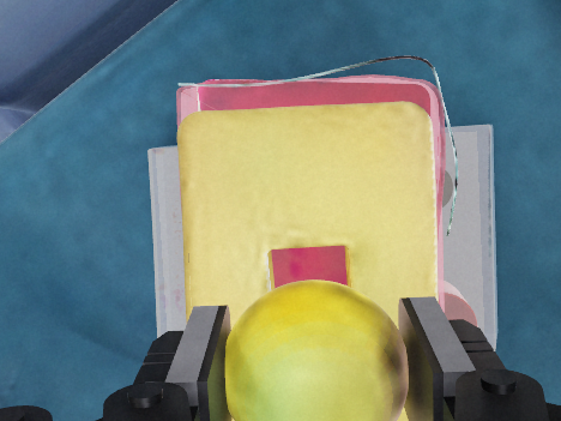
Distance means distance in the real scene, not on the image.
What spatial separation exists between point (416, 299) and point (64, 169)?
18.8cm

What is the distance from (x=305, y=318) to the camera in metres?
0.136

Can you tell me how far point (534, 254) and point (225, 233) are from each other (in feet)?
0.452

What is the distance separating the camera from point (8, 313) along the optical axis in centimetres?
30.2

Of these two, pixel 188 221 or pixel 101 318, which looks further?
pixel 101 318

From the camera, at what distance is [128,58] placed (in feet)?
0.963

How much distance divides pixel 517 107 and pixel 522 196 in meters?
0.034

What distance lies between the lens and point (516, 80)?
0.953ft

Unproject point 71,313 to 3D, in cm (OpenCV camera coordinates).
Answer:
(-8.2, 4.0, 30.2)

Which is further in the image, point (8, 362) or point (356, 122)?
point (8, 362)

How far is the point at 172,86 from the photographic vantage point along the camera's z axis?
0.294 meters

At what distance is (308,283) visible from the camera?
145 mm

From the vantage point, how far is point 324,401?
0.132 metres

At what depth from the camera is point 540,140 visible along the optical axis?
0.958 ft

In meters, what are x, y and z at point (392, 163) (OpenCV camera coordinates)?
(0.031, -0.013, 0.214)

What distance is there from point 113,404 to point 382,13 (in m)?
0.216
